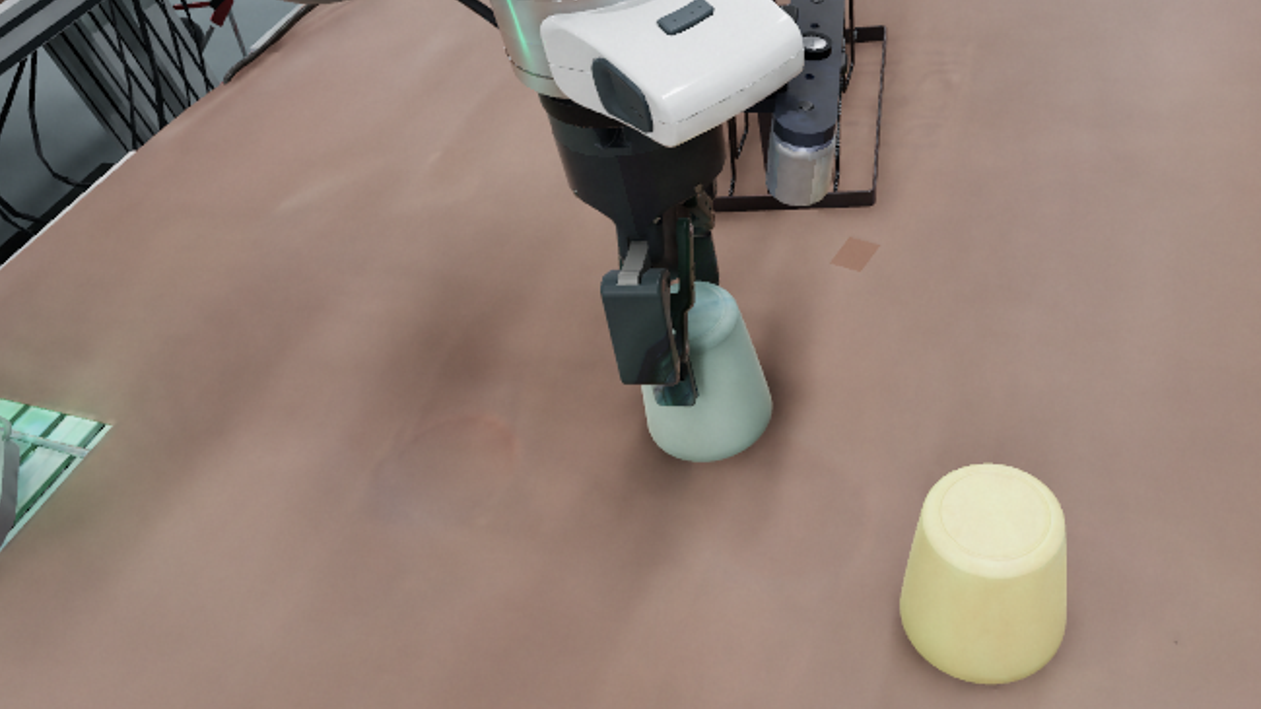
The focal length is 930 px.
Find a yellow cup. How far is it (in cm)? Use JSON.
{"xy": [970, 568], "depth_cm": 37.5}
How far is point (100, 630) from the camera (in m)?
0.54
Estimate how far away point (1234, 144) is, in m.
0.63
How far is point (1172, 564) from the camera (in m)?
0.45
